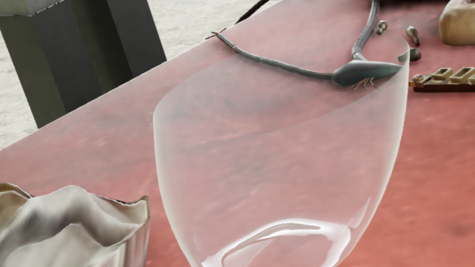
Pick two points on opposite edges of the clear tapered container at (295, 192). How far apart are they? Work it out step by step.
Real span ≈ 8.3 cm
Edge pixels: (159, 187), (401, 138)
Span in pixels = √((401 - 159)² + (187 - 138)²) = 247 px
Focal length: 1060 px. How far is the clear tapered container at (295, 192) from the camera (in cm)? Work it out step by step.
Distance = focal length × real span / span in pixels = 1060 × 8.3 / 247 = 35.6 cm
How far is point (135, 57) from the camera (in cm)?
118.3
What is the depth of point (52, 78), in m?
1.13
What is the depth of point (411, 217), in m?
0.39
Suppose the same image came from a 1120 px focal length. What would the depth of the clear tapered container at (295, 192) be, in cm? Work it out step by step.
Distance = focal length × real span / span in pixels = 1120 × 8.3 / 247 = 37.6 cm
